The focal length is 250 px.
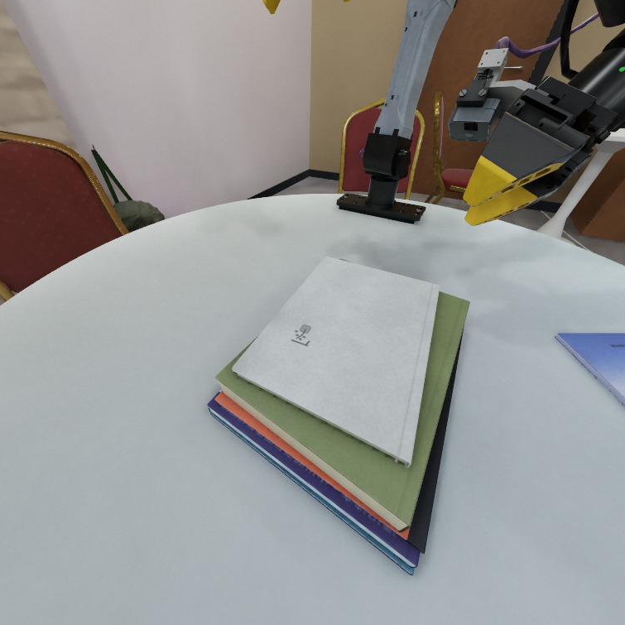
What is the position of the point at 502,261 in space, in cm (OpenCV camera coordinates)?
(32.6, -9.7, 46.0)

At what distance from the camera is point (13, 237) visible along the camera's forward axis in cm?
59.2

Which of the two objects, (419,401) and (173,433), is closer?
(419,401)

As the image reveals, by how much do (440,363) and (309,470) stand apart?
0.478 feet

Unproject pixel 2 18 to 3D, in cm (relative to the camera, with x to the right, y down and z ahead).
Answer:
(-106.9, -101.9, 69.0)

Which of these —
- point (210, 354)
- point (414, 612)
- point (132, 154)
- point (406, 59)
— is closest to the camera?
point (414, 612)

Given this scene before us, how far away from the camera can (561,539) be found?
0.652 ft

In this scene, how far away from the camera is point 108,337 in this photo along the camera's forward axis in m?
0.30

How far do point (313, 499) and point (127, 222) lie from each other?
1729 mm

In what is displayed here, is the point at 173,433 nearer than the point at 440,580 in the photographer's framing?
No

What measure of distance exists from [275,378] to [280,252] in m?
0.30

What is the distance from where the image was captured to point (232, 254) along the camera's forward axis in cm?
44.6

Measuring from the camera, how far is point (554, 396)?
27.7cm

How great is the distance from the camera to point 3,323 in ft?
0.99

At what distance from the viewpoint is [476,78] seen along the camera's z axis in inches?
9.82

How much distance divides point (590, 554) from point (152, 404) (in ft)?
1.16

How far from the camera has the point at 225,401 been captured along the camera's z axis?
22.6 centimetres
